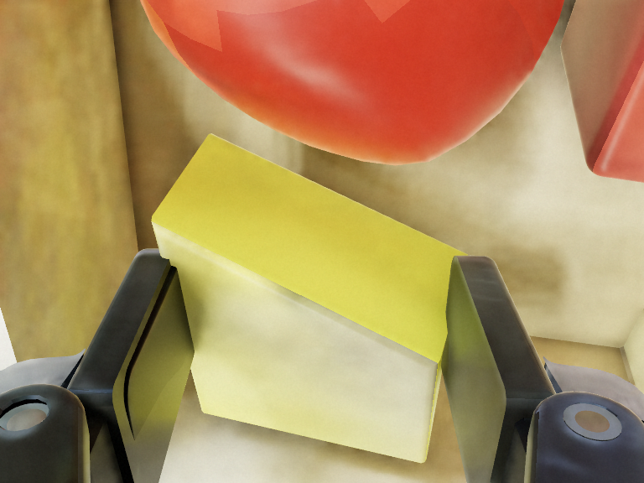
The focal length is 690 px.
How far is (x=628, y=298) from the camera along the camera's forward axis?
0.164m

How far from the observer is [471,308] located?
98 mm

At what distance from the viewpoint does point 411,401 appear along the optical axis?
0.386 feet

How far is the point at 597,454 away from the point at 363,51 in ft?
0.156

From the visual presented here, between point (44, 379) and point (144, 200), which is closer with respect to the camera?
point (44, 379)

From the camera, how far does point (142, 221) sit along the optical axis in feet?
0.544

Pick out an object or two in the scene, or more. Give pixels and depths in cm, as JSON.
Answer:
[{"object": "yellow wedge", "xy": [301, 324], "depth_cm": 11.0}]

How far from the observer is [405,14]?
0.073 metres

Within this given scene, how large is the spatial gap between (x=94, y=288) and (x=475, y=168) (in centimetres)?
8.4

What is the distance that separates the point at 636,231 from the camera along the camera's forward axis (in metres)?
0.152

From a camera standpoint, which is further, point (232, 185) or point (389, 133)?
point (232, 185)

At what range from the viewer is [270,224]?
113 millimetres

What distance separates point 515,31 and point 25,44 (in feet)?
0.230

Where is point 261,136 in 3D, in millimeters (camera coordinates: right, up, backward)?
(-13, 22, -147)

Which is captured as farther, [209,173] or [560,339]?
[560,339]

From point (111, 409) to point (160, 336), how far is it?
0.064ft

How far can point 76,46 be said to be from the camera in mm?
121

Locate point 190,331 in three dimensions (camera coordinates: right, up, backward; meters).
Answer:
(-0.022, -0.015, -0.119)
